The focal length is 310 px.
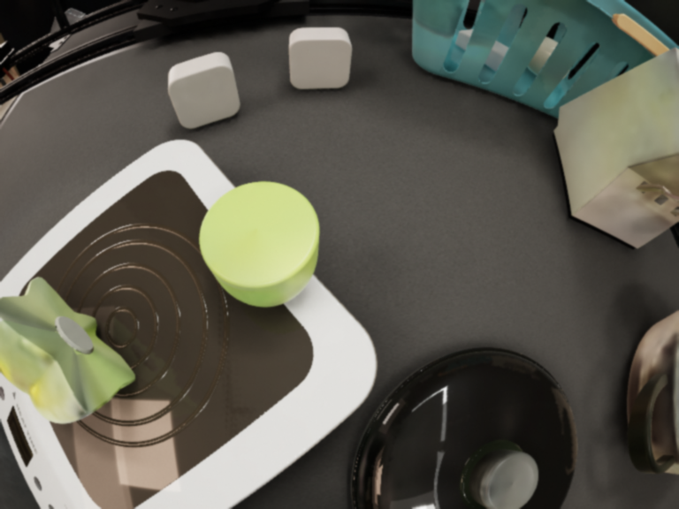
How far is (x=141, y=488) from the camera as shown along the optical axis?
0.072 meters

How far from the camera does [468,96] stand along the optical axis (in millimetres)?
223

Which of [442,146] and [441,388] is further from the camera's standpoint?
[442,146]

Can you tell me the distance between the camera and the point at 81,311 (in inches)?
3.78

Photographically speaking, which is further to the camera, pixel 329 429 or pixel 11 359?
pixel 329 429

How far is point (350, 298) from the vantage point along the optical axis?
144 millimetres

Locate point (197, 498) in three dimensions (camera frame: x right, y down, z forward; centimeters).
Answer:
(-4.6, 8.0, 7.4)

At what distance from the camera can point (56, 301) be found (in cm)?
7.4

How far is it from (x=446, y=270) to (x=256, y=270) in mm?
108

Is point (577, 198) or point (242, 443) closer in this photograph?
point (242, 443)

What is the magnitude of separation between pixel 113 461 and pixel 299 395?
2.98 inches

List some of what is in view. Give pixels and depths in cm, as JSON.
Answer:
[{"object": "white rounded block", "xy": [312, 66], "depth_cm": 18.8}]

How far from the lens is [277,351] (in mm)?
98

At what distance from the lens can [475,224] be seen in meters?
0.167

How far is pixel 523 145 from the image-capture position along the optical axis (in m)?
0.203

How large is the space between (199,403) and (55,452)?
0.075 m

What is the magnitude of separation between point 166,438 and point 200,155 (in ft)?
0.391

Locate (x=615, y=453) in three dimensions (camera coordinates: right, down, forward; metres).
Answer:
(0.166, 0.119, 0.108)
